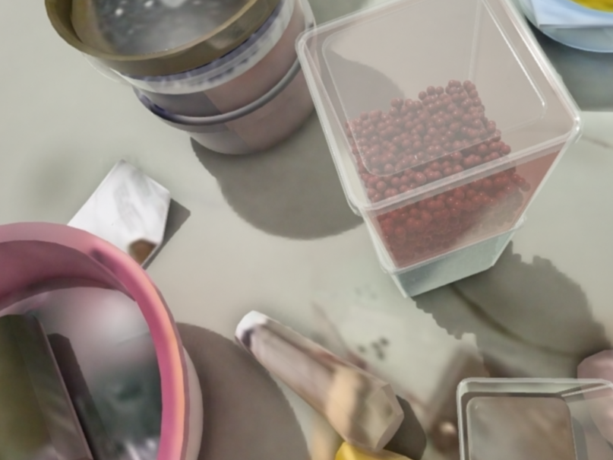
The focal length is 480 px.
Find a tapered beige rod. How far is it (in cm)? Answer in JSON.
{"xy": [370, 398], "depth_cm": 18.4}
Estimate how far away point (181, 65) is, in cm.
18.8
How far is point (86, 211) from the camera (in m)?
0.262
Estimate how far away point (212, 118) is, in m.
0.227
